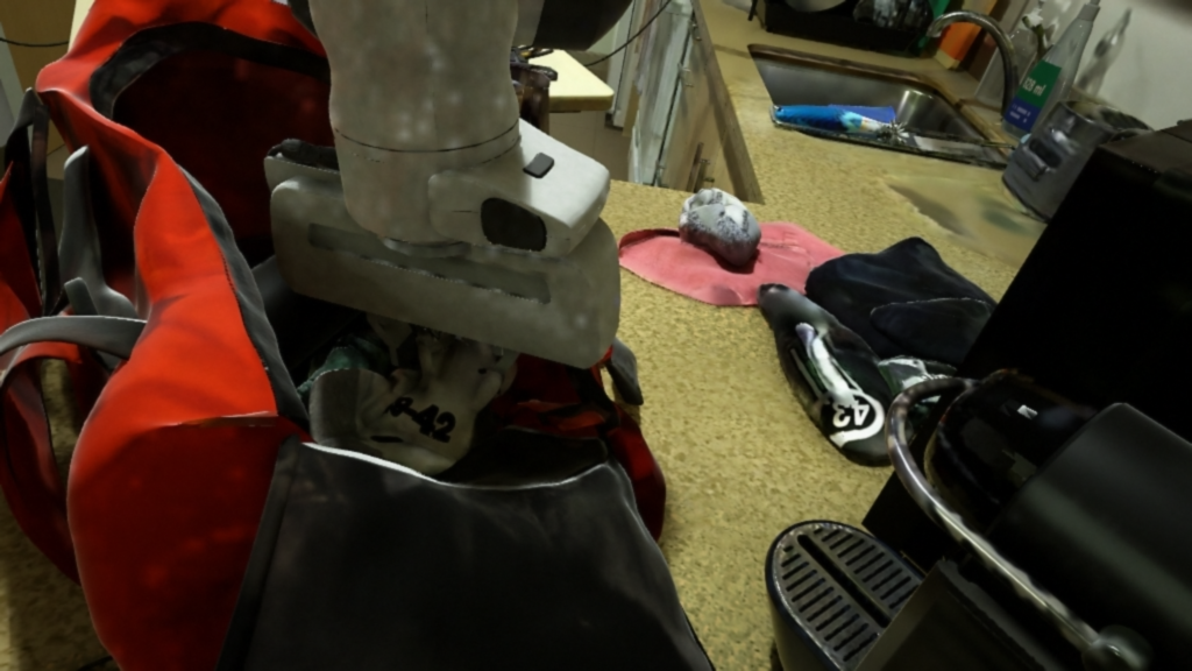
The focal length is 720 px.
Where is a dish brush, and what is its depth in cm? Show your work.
Position in the image: (818, 119)
Edges: (779, 107), (907, 134)
Apparent size = sqrt((907 - 779)**2 + (134 - 107)**2) = 131 px
Actual size ~ 21.2 cm
Depth = focal length * actual size / apparent size = 720 * 21.2 / 131 = 116.5 cm
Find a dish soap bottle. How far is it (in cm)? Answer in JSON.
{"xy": [1037, 86], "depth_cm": 128.1}
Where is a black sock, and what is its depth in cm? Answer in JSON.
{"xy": [850, 407], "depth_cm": 59.0}
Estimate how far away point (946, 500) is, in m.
0.30
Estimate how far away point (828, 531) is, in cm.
43.2
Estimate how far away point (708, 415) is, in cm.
58.6
